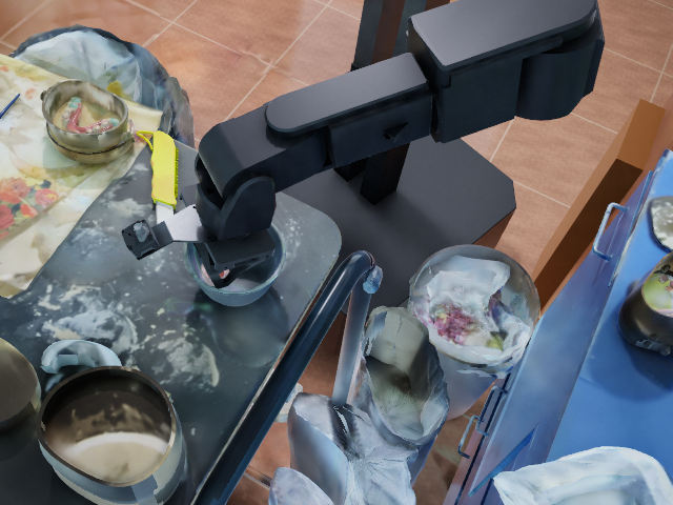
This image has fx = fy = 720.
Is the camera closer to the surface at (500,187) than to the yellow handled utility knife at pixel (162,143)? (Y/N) N
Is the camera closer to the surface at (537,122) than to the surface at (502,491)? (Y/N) N
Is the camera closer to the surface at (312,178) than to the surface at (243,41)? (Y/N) Y
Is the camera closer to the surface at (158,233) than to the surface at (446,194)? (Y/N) Y
